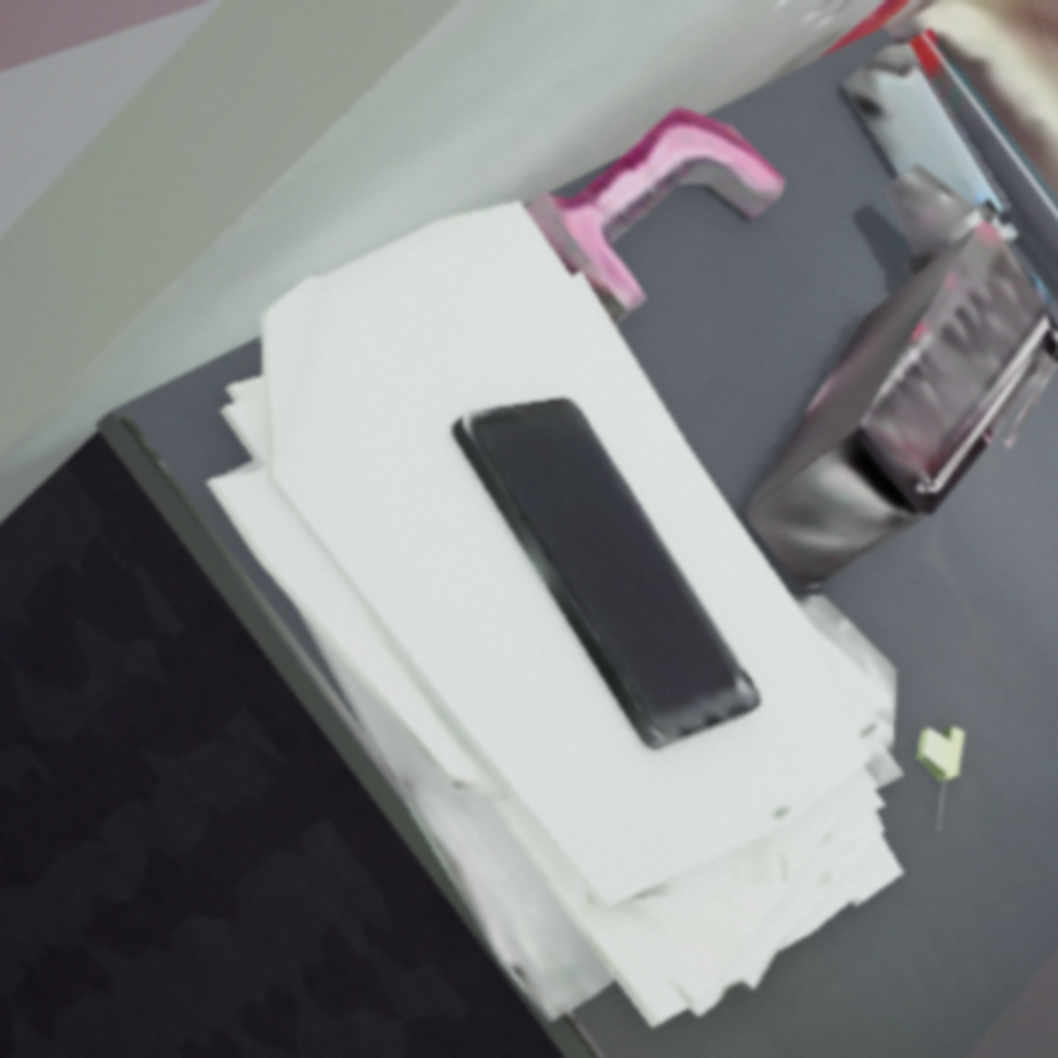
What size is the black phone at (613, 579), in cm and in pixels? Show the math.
Real size ≈ 17.3 cm
Opposite edges: (504, 406), (708, 729)
Size in the image = √((708 - 504)² + (729 - 406)²) = 382 px
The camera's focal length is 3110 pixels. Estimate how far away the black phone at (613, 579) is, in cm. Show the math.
Distance from the camera = focal length × real size / size in the image = 3110 × 17.3 / 382 = 140.8 cm
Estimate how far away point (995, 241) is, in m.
1.664
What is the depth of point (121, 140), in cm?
115.7
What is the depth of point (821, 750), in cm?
145.4
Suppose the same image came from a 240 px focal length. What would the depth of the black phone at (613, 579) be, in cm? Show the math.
Distance from the camera = focal length × real size / size in the image = 240 × 17.3 / 382 = 10.9 cm
